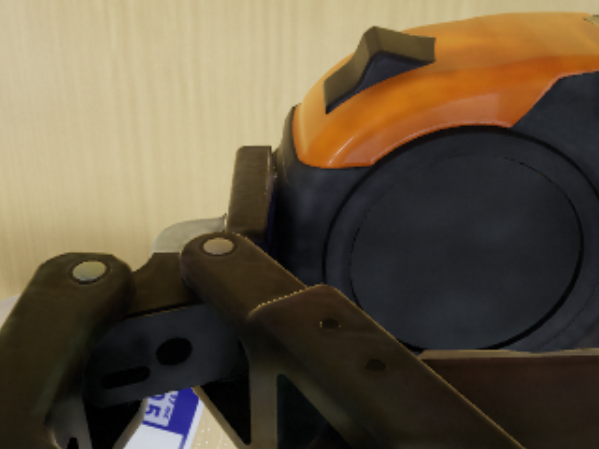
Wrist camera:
Question: What's the camera depth reading for the surface at (395, 367)?
Answer: 8.9 centimetres

Question: Please compute the straight-line distance between the surface at (266, 154) and the surface at (60, 234).
Answer: 16.4 centimetres

Question: Who is nearer to the camera, the surface at (60, 234) or the surface at (435, 14)?
Answer: the surface at (435, 14)

Question: Between the surface at (496, 60) and the surface at (515, 412), what's the distance?
Answer: 6.4 centimetres

Question: closer one? the surface at (496, 60) / the surface at (266, 154)
Answer: the surface at (496, 60)

